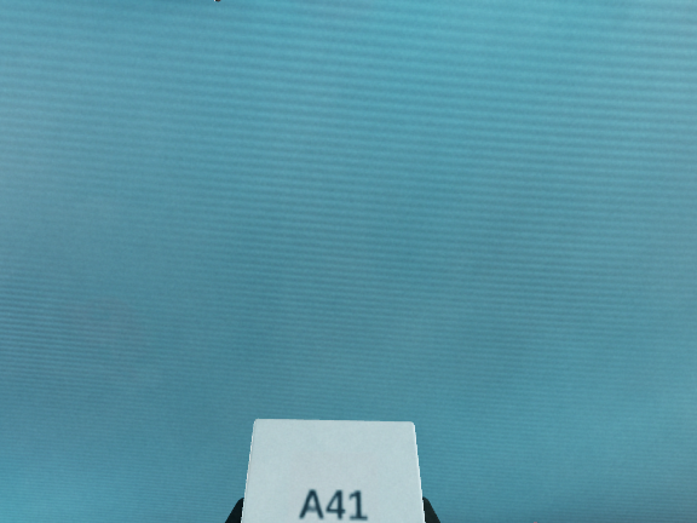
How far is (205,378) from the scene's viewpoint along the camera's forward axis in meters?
0.17

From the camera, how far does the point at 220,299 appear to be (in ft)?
0.49

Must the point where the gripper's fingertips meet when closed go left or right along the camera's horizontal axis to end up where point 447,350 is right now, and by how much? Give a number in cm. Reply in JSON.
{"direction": "right", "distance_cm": 3.2}

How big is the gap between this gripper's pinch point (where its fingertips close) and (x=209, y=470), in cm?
11.1

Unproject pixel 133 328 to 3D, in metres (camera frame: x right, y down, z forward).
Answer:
(-0.062, 0.019, 0.155)

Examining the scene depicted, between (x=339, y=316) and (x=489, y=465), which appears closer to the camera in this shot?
(x=339, y=316)

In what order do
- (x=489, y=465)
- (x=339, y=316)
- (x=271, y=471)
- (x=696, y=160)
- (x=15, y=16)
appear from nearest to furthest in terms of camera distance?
(x=271, y=471), (x=15, y=16), (x=696, y=160), (x=339, y=316), (x=489, y=465)

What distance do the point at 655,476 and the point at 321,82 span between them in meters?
0.18

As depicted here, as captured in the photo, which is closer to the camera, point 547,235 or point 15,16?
point 15,16

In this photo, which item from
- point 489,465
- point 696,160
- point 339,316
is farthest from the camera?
point 489,465

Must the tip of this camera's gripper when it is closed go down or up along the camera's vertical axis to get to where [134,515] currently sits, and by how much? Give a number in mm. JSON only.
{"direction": "down", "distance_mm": 53}

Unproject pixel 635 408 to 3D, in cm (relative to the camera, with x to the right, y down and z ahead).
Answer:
(9.1, 4.7, 17.6)

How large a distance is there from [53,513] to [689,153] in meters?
0.24

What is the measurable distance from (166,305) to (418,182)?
0.08 m

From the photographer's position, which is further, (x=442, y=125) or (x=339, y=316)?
(x=339, y=316)

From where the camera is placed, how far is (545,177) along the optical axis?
0.13 m

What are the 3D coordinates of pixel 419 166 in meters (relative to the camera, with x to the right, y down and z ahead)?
(0.017, -0.022, 0.128)

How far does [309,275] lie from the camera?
0.14 m

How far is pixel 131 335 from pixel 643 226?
0.14 m

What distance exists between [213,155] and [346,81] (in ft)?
0.12

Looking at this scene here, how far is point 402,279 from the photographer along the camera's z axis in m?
0.15

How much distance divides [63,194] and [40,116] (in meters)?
0.02

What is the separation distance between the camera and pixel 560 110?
0.12 metres

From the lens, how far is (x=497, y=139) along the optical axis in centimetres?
12.5

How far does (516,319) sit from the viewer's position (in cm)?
15.5

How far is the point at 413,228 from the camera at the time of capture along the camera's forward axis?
13.8 centimetres

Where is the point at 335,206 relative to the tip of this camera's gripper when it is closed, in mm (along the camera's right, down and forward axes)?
(0, -59, 38)
